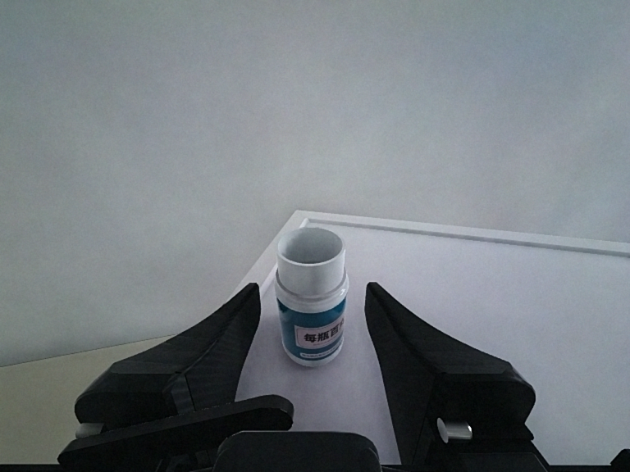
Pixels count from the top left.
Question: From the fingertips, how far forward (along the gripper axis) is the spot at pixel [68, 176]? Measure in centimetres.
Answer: I'd say 13.9 cm.

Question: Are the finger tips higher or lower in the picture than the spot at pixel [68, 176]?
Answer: In the picture, the finger tips appear lower than the spot at pixel [68, 176].

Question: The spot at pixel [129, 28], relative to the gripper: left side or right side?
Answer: Should be left.

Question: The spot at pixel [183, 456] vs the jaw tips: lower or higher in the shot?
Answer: The spot at pixel [183, 456] is lower in the shot.

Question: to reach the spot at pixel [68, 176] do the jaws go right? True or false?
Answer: false

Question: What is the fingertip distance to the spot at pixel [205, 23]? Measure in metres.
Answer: 0.261 m away.

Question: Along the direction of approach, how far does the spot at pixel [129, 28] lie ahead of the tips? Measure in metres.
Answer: The spot at pixel [129, 28] is 0.138 m ahead.

